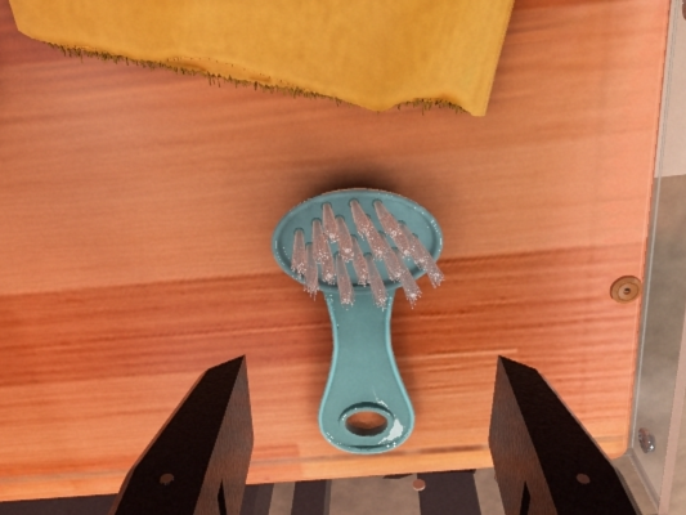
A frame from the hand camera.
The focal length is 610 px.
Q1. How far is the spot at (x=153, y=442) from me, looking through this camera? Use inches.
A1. ~4.3 inches

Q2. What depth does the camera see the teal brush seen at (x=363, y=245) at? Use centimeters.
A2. ~15.6 centimeters

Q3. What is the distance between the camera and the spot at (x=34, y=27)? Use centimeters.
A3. ~14.3 centimeters

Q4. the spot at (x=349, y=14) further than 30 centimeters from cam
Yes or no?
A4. no

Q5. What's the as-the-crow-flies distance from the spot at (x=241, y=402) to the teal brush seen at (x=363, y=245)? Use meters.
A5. ~0.050 meters

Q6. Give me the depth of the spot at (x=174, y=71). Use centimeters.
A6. ~15.1 centimeters

